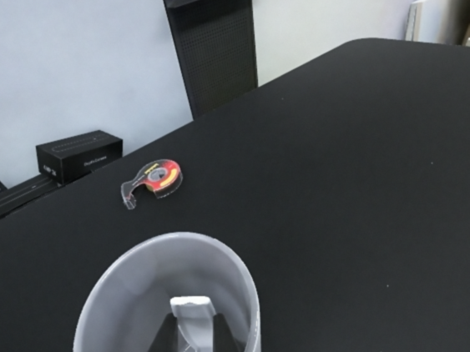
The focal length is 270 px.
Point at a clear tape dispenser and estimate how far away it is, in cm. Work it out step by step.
Location: (155, 177)
Endpoints: (122, 193), (180, 170)
Span in the image = sqrt((180 - 122)^2 + (193 - 170)^2) = 62 px
Physical span: about 8.6 cm
Depth = focal length * physical span / span in the image = 270 * 8.6 / 62 = 37.5 cm
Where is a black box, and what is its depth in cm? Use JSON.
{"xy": [22, 191], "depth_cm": 67.9}
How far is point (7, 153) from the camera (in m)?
0.743
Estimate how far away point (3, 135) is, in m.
0.718
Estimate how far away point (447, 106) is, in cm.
39.6
